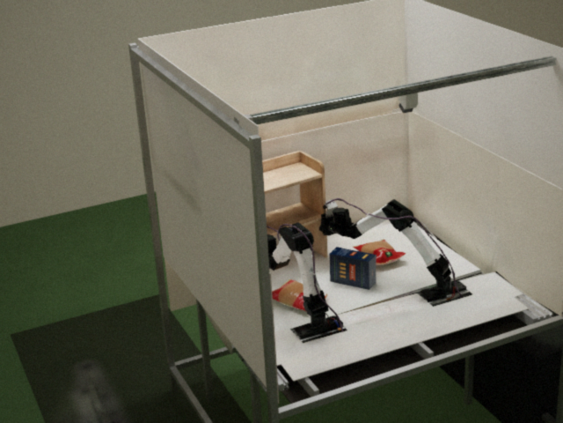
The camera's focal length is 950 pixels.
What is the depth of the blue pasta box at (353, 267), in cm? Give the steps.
True size ≈ 20.8 cm
Edge pixels: (330, 263), (375, 272)
Size in the image = √((375 - 330)² + (272 - 263)²) = 46 px
Depth = focal length · true size / size in the image = 950 · 20.8 / 46 = 429.6 cm
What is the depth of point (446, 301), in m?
4.146
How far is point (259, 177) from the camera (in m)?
3.067
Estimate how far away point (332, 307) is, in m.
4.109
